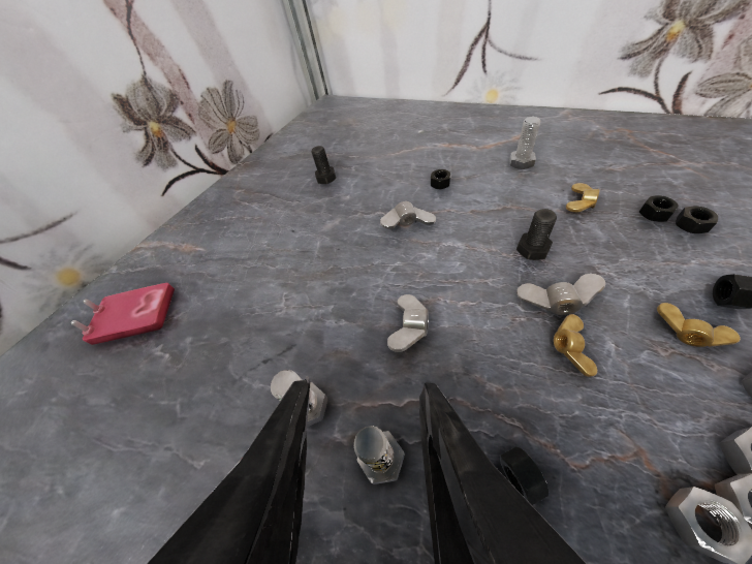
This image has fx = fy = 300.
What's the hand-relative offset to the black fastener at pixel (658, 211)?
1. left: 10 in, up: 0 in and forward: 7 in
2. right: 10 in, up: 0 in and forward: 7 in
=> 2
Is the brass wing nut at pixel (690, 334) to the gripper's left or to its right?
1. left
2. right
=> 2
Checking alignment with the black nut at pixel (727, 287): does the arm go left or right?
1. left
2. right
=> 2
If I'm the end effector, what's the offset to point (354, 498) from my fingertips?
1. left: 0 in, down: 4 in and forward: 1 in
2. left: 0 in, up: 4 in and forward: 1 in
=> 1
How far in the gripper's pointing direction does the black nut at pixel (727, 287) lie beyond the fingertips?
1. 9 in
2. 2 in
3. 4 in
=> 3
Relative to my gripper, is point (31, 315) on the left or the right?
1. right
2. left
=> 2
how far point (288, 176) from gripper fingers
1. 6 in
2. 14 in
=> 2
